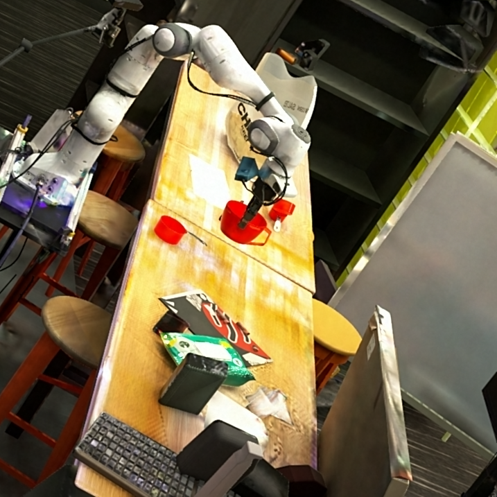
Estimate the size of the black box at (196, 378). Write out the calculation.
Real span ≈ 14.8 cm
Edges: (175, 408), (212, 358)
Span in pixels = √((212 − 175)² + (408 − 358)²) = 62 px
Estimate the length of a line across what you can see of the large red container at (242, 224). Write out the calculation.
Real span ≈ 15.5 cm
Edges: (222, 214), (269, 237)
Span in pixels = √((269 − 222)² + (237 − 214)²) = 52 px
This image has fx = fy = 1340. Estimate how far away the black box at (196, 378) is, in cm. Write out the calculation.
Depth = focal length × real span / span in pixels = 1340 × 14.8 / 62 = 319.9 cm
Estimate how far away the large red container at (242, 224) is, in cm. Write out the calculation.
Depth = focal length × real span / span in pixels = 1340 × 15.5 / 52 = 399.4 cm
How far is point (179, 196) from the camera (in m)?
4.30
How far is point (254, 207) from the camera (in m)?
3.85
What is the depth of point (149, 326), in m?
3.46
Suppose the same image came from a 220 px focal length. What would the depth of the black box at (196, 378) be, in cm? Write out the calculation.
Depth = focal length × real span / span in pixels = 220 × 14.8 / 62 = 52.5 cm
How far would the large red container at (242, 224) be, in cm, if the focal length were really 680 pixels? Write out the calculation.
Depth = focal length × real span / span in pixels = 680 × 15.5 / 52 = 202.7 cm
